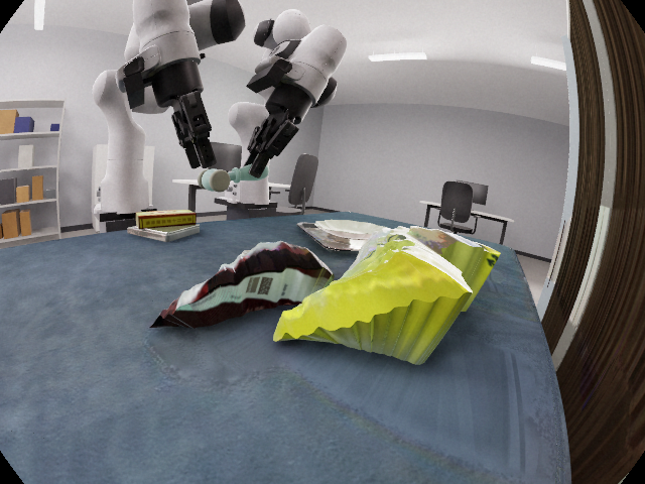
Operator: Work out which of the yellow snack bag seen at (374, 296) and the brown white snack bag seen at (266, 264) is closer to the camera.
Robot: yellow snack bag
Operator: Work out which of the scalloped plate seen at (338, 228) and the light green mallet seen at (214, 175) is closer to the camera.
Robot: light green mallet
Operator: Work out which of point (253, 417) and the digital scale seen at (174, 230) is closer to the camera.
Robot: point (253, 417)
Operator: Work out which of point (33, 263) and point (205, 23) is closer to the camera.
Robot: point (33, 263)
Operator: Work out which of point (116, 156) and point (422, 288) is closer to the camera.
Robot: point (422, 288)
